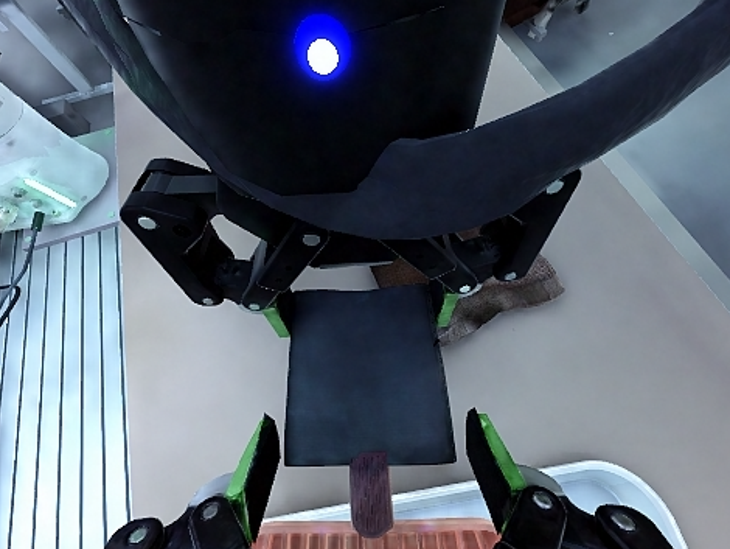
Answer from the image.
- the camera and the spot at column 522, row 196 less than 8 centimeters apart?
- yes
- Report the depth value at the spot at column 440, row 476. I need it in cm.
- It's about 27.8 centimeters away.
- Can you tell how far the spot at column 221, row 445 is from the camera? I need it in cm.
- That's 29.1 centimeters.
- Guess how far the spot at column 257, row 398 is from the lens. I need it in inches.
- It's 12.0 inches away.
